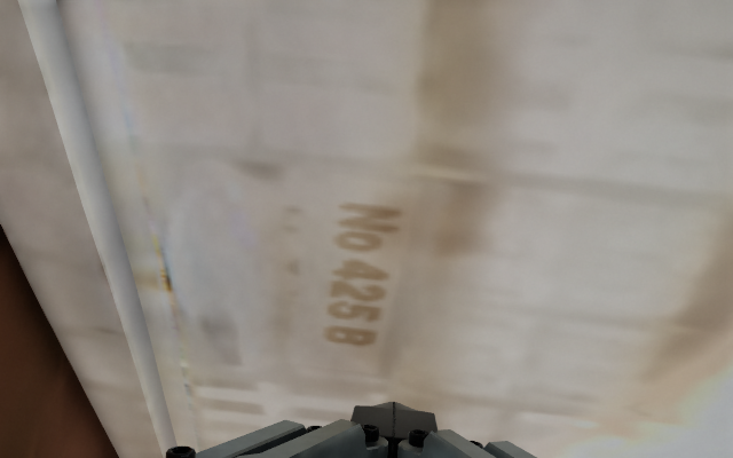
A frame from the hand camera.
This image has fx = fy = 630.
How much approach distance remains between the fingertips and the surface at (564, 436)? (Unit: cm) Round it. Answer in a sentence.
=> Along where the gripper points, the separation between its tips and the surface at (564, 436) is 2 cm.
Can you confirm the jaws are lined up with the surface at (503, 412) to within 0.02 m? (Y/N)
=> N
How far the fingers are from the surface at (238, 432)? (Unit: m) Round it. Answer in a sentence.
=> The surface at (238, 432) sits 0.08 m from the gripper's fingertips.
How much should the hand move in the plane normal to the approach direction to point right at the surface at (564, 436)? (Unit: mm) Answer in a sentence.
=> The sideways and vertical offset from the gripper's axis to the surface at (564, 436) is 65 mm to the right and 15 mm down.
